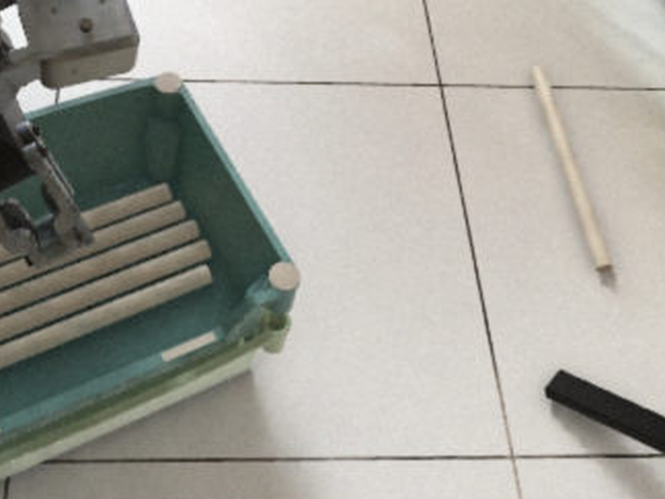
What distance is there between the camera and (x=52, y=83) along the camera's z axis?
1.148 ft

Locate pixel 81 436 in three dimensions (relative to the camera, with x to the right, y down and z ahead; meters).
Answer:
(-0.191, 0.142, 0.656)

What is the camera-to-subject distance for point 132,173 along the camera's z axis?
750mm

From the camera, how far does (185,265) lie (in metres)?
0.704

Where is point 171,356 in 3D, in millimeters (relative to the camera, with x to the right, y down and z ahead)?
(-114, 75, 611)

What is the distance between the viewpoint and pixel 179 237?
71.2 centimetres

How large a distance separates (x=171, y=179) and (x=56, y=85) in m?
0.406

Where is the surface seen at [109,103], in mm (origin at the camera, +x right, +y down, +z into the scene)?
(-178, -116, 683)

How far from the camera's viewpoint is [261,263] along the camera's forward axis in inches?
25.61

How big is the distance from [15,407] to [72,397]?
0.076m

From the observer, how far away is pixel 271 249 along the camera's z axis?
2.061 ft

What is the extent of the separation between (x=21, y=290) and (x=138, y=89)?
18.3 centimetres

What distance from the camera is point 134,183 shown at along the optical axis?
75.2 centimetres

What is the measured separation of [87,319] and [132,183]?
14.5 centimetres

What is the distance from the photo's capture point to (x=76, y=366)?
0.656 meters

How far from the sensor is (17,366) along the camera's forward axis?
64.9 cm
